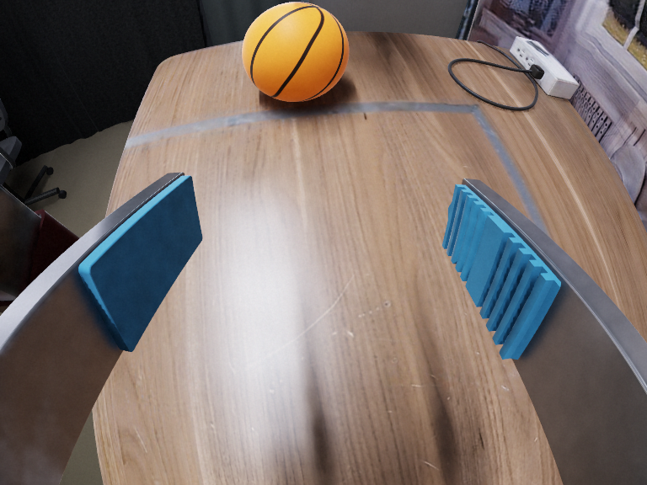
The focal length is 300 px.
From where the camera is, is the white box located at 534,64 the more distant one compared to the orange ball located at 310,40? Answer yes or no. yes
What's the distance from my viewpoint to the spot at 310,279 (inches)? 9.5 inches
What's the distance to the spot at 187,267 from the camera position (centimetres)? 24.3 centimetres
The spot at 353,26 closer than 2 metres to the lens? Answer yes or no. yes
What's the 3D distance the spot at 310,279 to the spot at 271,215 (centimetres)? 7.1 centimetres
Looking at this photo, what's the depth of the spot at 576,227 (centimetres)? 26.6 centimetres
